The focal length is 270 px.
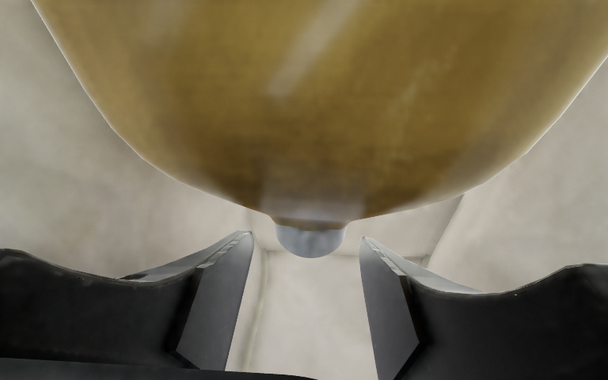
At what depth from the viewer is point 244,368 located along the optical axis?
156 mm

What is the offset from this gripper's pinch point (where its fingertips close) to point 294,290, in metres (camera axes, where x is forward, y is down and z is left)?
(0.079, 0.060, 0.009)

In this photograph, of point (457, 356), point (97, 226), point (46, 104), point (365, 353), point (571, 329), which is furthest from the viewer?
point (365, 353)

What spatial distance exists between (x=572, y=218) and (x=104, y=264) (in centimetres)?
17.7

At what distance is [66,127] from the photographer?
0.083 meters

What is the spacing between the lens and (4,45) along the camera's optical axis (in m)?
0.067

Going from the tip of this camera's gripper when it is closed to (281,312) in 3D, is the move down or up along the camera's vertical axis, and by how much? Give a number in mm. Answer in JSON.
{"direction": "down", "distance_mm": 70}

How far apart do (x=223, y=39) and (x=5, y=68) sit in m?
0.064

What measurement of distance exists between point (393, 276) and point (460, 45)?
0.223 feet

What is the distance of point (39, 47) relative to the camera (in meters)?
0.073

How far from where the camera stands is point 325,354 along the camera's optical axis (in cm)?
18.8

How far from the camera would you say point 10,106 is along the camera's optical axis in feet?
0.231

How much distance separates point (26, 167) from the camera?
3.02 inches

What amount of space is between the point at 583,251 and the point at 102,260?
7.03 inches

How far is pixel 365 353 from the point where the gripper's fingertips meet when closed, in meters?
0.113

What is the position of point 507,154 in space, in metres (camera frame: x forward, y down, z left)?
(0.062, -0.008, -0.047)

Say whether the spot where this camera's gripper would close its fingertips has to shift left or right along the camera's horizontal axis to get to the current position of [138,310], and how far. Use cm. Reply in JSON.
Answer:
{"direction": "left", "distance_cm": 3.7}

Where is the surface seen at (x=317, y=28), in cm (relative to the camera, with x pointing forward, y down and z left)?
(4.5, -2.7, -0.2)

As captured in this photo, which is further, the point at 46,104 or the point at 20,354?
the point at 46,104

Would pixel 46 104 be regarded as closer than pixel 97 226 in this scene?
Yes

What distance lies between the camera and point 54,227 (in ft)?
0.283

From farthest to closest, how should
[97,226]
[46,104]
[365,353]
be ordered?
[365,353]
[97,226]
[46,104]

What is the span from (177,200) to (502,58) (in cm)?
13.4

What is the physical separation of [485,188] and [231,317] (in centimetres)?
14.0

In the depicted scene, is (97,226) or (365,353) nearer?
(97,226)

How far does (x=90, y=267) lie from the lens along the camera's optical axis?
0.098 meters

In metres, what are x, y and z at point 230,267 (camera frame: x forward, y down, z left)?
(0.110, 0.032, 0.030)
